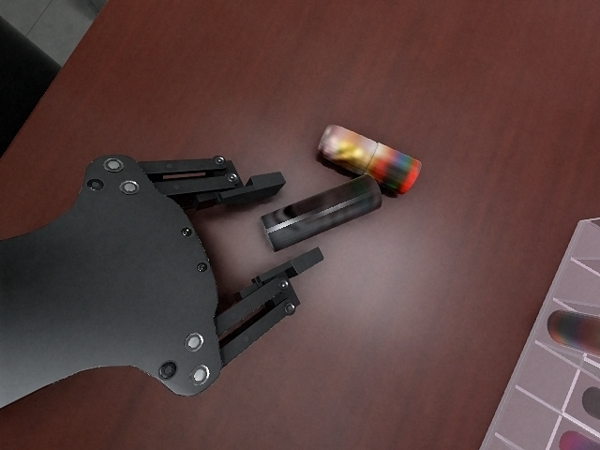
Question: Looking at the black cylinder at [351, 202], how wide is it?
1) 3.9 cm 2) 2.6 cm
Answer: 2) 2.6 cm

